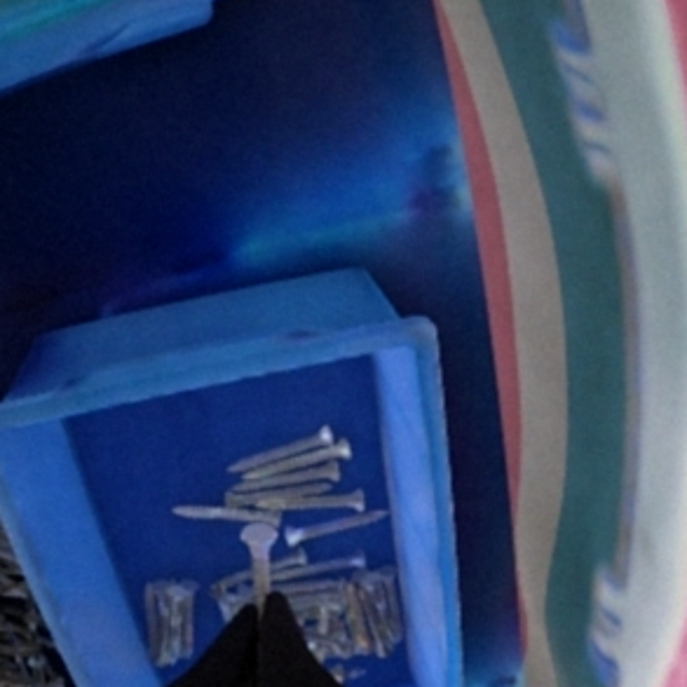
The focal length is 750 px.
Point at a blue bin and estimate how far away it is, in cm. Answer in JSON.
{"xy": [78, 406], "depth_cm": 13.8}
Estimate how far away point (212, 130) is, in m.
0.165
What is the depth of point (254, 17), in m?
0.154
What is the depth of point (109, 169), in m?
0.166
